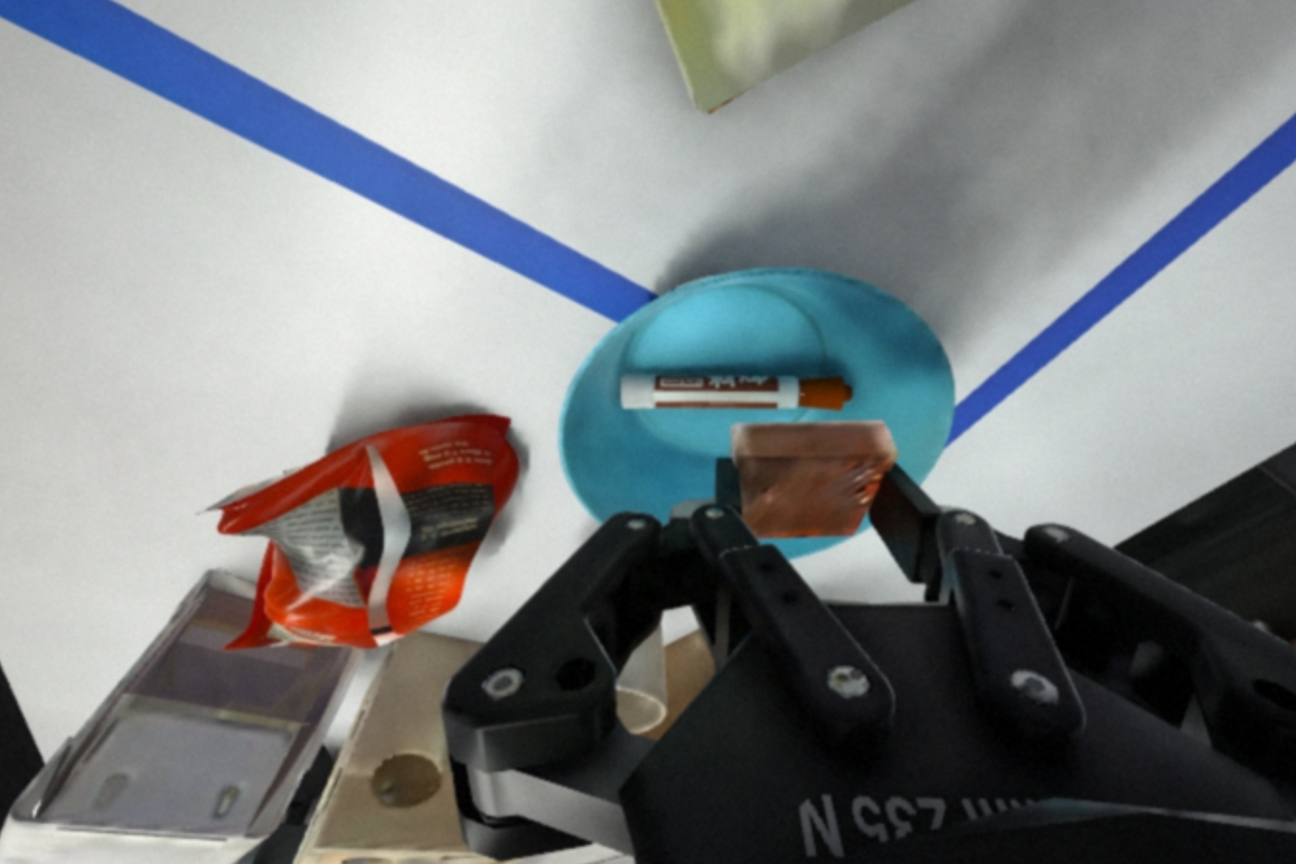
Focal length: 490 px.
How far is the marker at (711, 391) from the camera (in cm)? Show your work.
Physical size ≈ 9.1 cm
Edges: (621, 391), (798, 391)
Size in the image = 798 − 621 = 177 px
Distance from the camera = focal length × physical size ÷ size in the image = 490 × 9.1 ÷ 177 = 25.2 cm
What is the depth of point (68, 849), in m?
0.26
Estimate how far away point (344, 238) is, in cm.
21.2
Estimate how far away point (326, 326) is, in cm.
23.7
